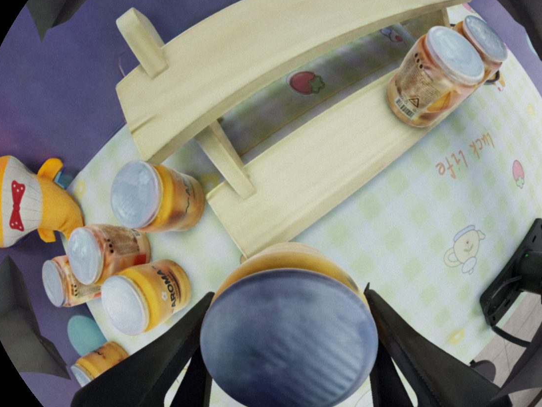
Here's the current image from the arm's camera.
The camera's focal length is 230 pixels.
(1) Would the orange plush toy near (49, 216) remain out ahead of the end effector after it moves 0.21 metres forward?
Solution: nope
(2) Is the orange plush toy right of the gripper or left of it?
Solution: left
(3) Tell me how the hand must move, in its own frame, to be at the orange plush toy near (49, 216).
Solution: 0.335 metres left, 0.021 metres down and 0.086 metres forward
